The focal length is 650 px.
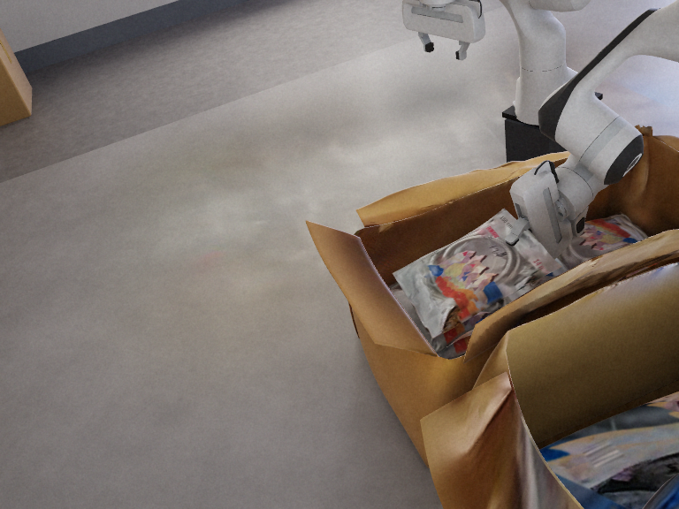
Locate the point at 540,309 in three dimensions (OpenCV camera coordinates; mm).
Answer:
(314, 86, 1019)

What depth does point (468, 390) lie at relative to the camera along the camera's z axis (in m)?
1.05

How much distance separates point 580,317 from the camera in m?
0.99

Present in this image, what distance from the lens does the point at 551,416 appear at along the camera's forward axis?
3.833ft

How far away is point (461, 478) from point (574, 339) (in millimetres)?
338

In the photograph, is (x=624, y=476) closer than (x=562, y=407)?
Yes

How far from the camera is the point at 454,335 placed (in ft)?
3.75

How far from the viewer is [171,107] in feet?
9.07

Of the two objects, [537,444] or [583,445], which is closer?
[583,445]

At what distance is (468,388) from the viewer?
104.7cm

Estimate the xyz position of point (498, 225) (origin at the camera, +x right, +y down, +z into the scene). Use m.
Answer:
(0.289, -0.052, 1.188)

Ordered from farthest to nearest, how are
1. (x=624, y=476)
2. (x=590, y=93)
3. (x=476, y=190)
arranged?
(x=476, y=190) → (x=590, y=93) → (x=624, y=476)

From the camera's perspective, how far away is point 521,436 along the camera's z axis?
2.755 feet

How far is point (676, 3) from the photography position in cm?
94.5

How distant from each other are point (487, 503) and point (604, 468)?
0.34 meters

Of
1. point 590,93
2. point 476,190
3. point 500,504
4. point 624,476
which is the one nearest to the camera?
point 500,504

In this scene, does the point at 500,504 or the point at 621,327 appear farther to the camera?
the point at 621,327

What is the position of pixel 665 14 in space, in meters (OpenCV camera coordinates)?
(0.475, -0.350, 0.953)

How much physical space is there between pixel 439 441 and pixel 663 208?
2.654 ft

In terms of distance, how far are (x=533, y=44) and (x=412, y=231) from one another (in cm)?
60.0

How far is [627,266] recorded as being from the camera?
3.259ft
